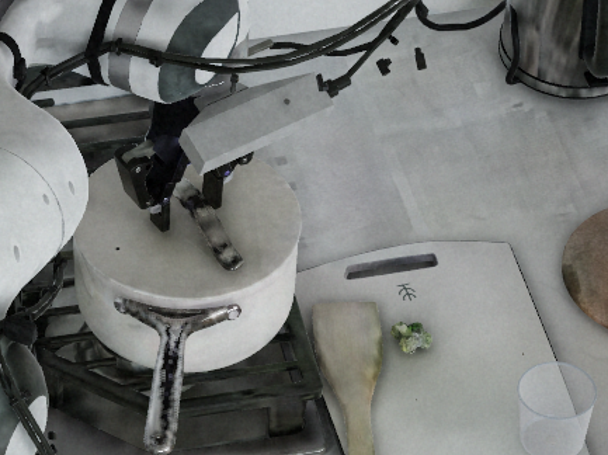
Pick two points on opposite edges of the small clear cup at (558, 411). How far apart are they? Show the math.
Actual size ≈ 6.3 cm
Endpoints: (519, 411), (592, 411)
Size in the image = 592 - 519 = 73 px
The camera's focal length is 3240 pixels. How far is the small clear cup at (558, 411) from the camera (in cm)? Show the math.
Distance = focal length × actual size / size in the image = 3240 × 6.3 / 73 = 279.6 cm
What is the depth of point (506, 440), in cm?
285.8
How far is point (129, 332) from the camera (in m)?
2.82
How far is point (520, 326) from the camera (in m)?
2.96
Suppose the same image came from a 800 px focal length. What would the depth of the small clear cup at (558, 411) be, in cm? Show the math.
Distance = focal length × actual size / size in the image = 800 × 6.3 / 73 = 69.0 cm
